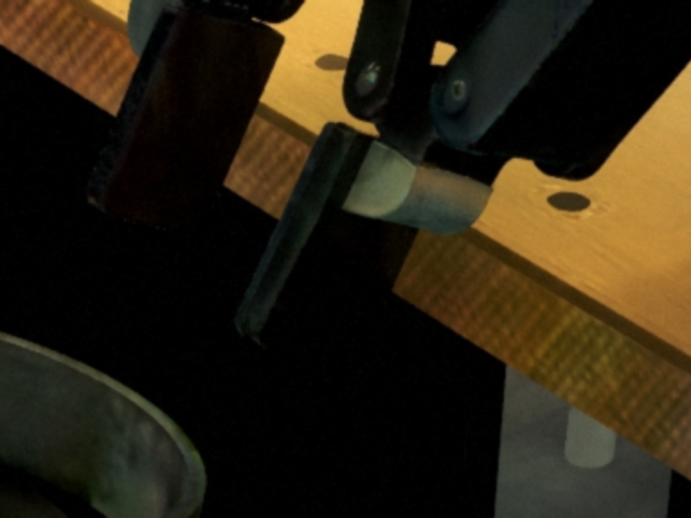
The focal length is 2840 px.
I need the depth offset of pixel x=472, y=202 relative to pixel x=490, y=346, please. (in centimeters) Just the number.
-17.6
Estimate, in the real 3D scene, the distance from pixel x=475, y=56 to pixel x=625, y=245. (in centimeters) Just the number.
19.2
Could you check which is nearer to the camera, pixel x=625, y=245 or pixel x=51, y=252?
pixel x=625, y=245
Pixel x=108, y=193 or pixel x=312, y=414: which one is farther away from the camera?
pixel x=312, y=414
